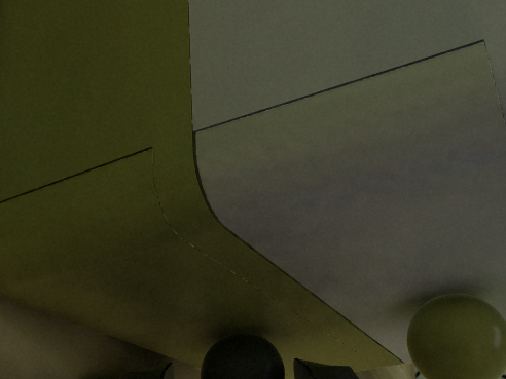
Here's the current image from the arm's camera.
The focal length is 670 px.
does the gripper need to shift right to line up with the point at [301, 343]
Yes
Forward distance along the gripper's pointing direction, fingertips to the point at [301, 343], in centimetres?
1.3 centimetres
